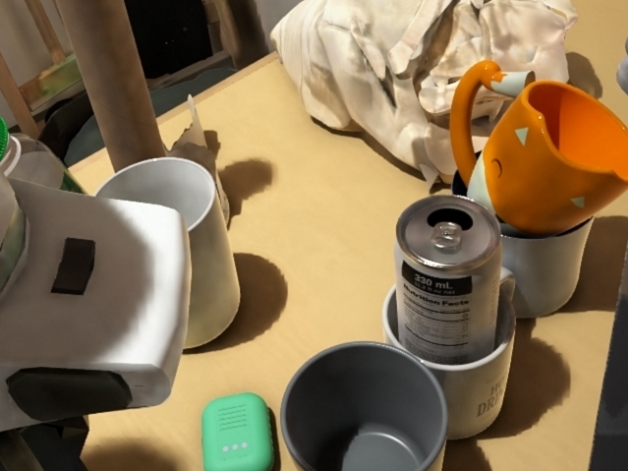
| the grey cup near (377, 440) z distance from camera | 0.465 meters. |
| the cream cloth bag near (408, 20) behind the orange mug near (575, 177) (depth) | 0.202 meters. |
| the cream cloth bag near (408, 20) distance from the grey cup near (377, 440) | 0.354 meters. |
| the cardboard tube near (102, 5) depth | 0.458 meters. |
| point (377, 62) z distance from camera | 0.571 meters. |
